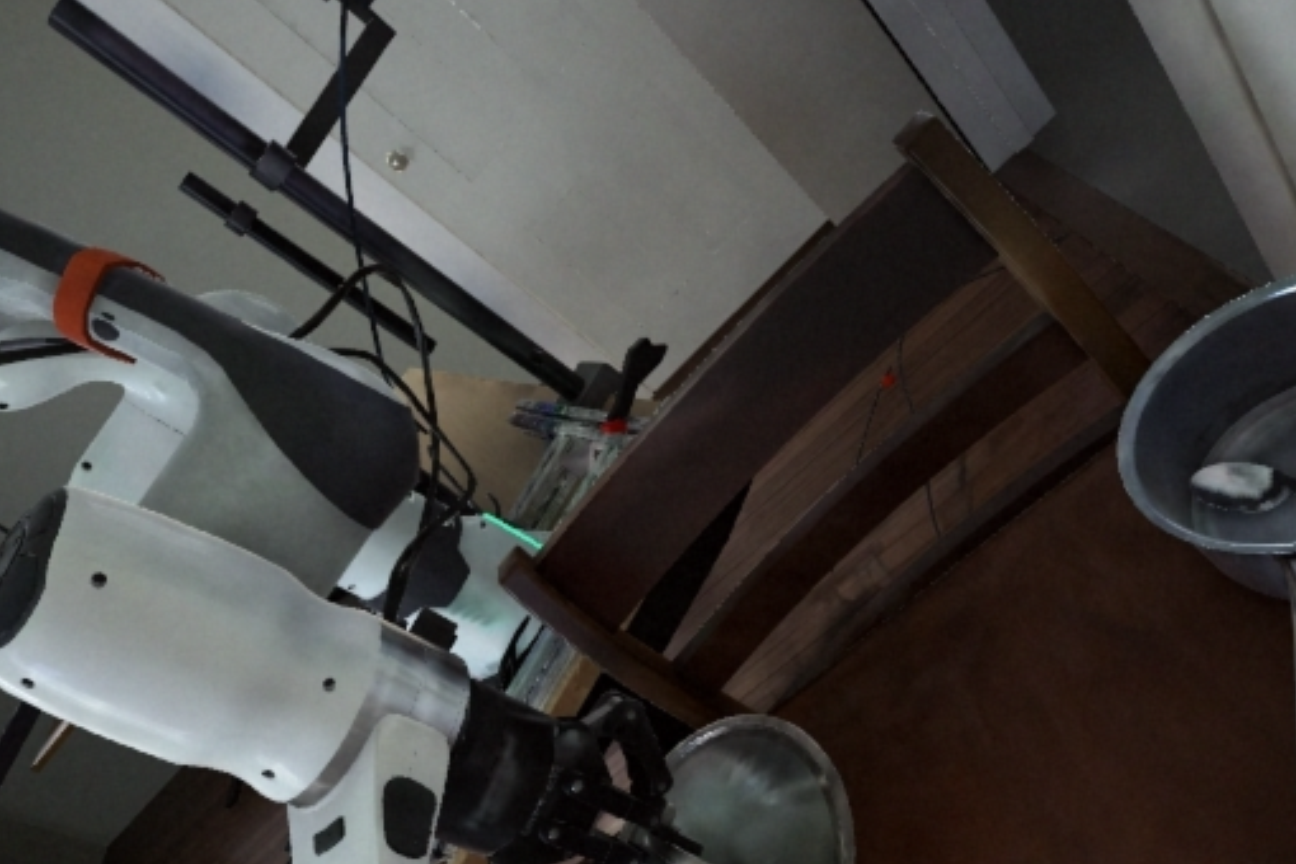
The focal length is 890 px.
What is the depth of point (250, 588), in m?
0.35
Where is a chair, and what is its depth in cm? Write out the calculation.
Location: (745, 400)
Opposite edges: (631, 691), (1049, 240)
Apparent span = sqrt((1049 - 631)**2 + (691 - 240)**2) = 615 px
Actual span ~ 41.4 cm
Distance = focal length * actual span / apparent span = 890 * 41.4 / 615 = 59.9 cm
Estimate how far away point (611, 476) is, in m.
0.64
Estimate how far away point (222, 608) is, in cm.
33.3
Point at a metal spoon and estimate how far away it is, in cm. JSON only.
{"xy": [1246, 491], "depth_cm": 47.7}
